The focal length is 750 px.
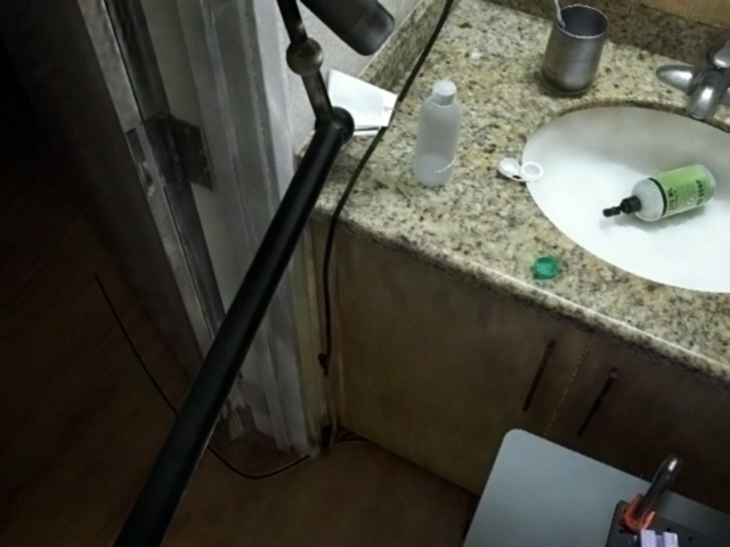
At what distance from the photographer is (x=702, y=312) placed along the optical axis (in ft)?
3.093

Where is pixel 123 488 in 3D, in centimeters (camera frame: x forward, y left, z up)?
(167.3, 53.7, -47.9)

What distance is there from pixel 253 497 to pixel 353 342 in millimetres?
520

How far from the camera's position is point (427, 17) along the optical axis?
3.940ft

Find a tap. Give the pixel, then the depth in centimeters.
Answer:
(706, 86), 107.0 centimeters

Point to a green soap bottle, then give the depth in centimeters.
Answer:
[666,197], 117.3 centimeters

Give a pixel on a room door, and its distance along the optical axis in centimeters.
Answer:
(137, 228), 128.5 centimeters

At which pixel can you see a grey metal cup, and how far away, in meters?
[566, 62], 1.125 meters

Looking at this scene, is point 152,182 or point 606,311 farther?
point 152,182

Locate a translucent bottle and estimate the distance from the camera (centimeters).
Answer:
[431, 153], 101.1 centimeters

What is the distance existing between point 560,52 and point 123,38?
0.627m

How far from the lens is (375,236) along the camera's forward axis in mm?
1026

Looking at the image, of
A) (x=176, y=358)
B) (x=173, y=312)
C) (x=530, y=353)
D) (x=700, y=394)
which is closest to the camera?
(x=700, y=394)

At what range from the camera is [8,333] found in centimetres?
190.6

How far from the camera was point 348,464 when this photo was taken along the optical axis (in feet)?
5.602

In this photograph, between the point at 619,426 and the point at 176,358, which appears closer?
the point at 619,426

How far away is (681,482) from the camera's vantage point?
117.9cm

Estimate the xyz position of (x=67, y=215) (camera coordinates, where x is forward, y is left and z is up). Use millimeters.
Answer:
(2134, 844, 164)

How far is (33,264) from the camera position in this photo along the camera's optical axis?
2033mm

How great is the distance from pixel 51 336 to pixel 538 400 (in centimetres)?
127.8

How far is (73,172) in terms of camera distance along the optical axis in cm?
179.1

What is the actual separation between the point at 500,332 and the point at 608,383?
174 mm
